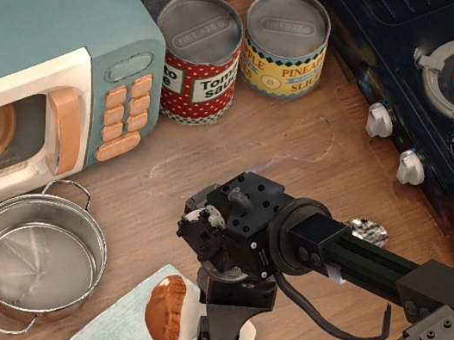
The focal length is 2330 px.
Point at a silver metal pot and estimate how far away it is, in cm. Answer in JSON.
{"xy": [54, 275], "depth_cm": 173.4}
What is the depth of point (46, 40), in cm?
166.2
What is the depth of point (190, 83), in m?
1.77
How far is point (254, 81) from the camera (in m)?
1.83
